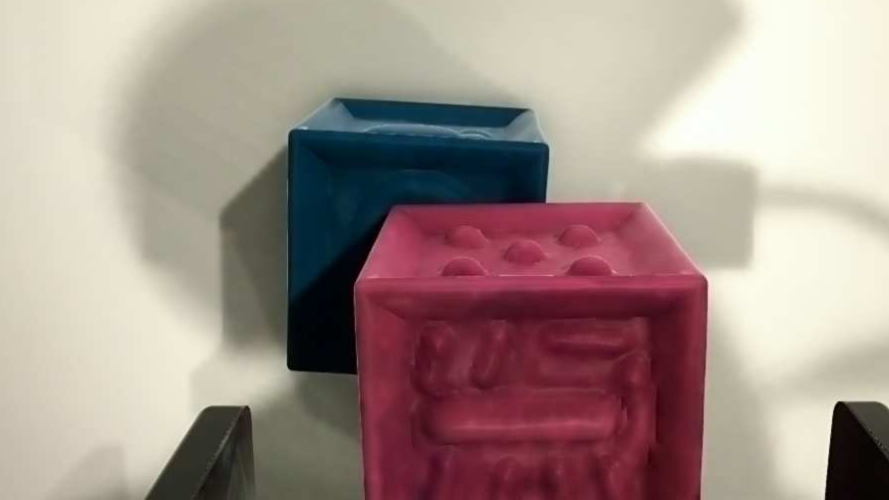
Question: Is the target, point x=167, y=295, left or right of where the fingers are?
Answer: For alignment with point x=167, y=295, the direction of travel is left.

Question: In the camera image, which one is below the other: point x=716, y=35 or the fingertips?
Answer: The fingertips appear below point x=716, y=35 in the camera image.

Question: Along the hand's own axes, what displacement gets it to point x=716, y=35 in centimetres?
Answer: Expressed in the hand's own frame, the displacement to point x=716, y=35 is 5 cm to the right, 6 cm up and 10 cm forward.

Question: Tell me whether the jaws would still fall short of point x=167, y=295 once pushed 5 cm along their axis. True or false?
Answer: True.

